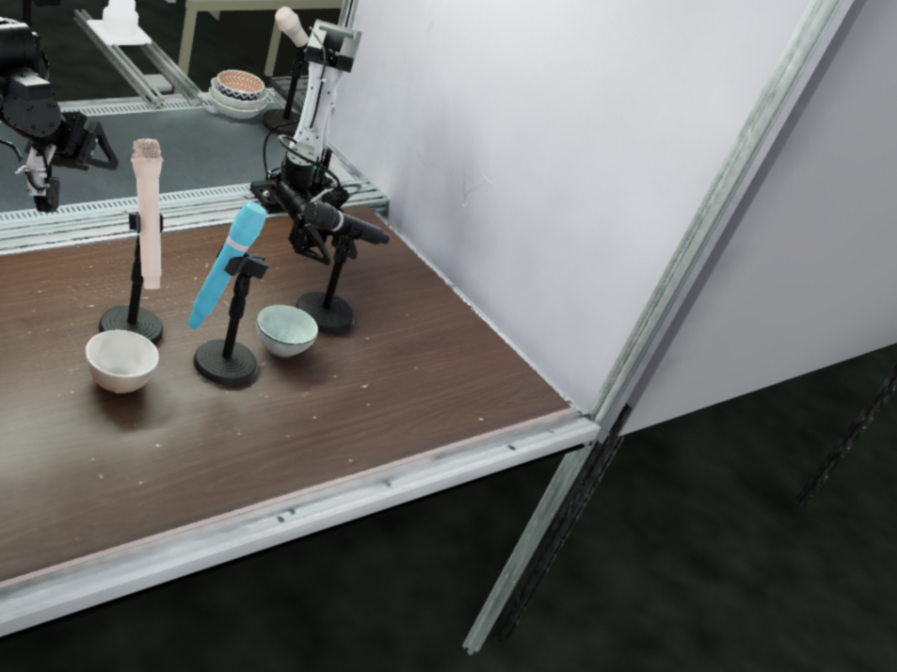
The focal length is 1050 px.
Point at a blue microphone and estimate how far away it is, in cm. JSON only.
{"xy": [249, 217], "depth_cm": 160.5}
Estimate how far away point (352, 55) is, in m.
1.929
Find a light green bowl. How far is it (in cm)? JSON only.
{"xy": [287, 321], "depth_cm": 189.9}
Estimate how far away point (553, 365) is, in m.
2.067
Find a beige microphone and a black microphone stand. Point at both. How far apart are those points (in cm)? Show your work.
Beige microphone: at (144, 173), depth ~ 163.7 cm
Black microphone stand: at (337, 315), depth ~ 197.2 cm
Offset across the image ~ 37.0 cm
Depth offset = 197.2 - 163.7 = 33.5 cm
Straight-line distance = sqrt(offset across the image**2 + depth offset**2) = sqrt(37.0**2 + 33.5**2) = 49.9 cm
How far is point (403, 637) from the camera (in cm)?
242.0
